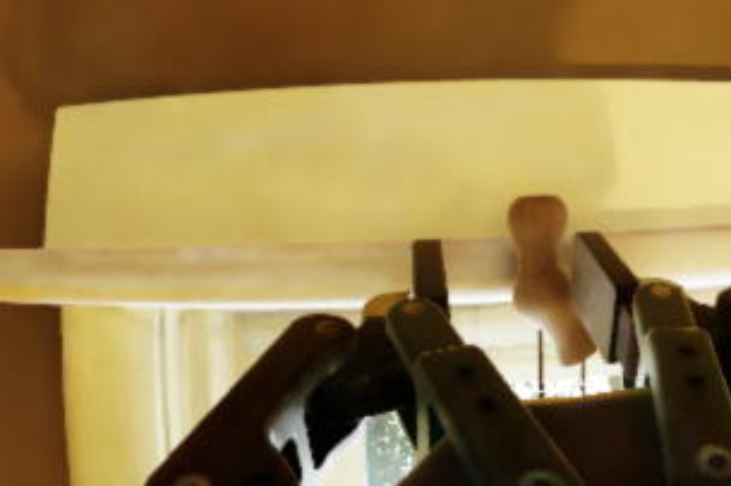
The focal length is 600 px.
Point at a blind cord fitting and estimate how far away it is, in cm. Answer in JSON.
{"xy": [530, 240], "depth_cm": 17.4}
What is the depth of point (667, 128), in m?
0.22
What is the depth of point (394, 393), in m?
0.12
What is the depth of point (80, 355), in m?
0.20
